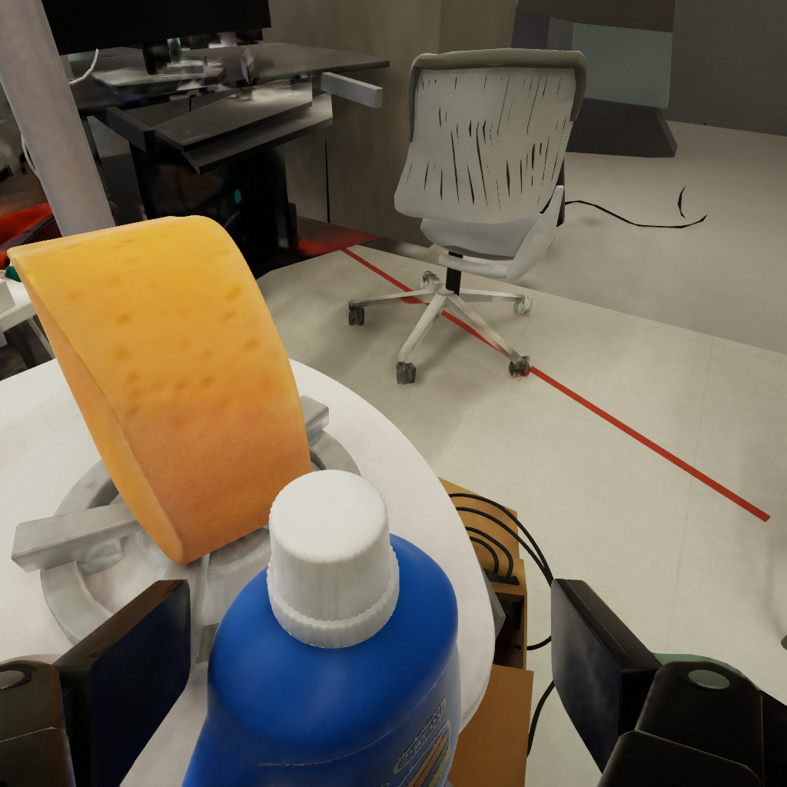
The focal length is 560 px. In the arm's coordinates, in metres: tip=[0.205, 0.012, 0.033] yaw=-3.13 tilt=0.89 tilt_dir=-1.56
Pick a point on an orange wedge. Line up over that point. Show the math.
Orange wedge: pixel (196, 424)
Going straight down, the gripper lands at: (377, 752)
Offset right in the picture ~ -0.045 m
Offset up in the picture ~ 0.041 m
Picture right, in the arm's axes = (cos(yaw), sin(yaw)) = (cos(-3.13), sin(-3.13)) = (-1.000, -0.012)
Picture up, in the arm's axes = (-sin(yaw), cos(yaw)) = (0.012, -1.000)
Move = offset right * picture right + offset up * picture up = -0.045 * (-1.000, -0.012) + 0.041 * (0.012, -1.000) = (0.045, -0.040) m
Goal = tip + move = (0.205, 0.012) + (0.045, -0.040) = (0.250, -0.028) m
Length of the move = sqrt(0.045**2 + (-0.040)**2) = 0.060 m
Lined up to begin with (within 0.02 m)? 0.060 >= 0.02, so no
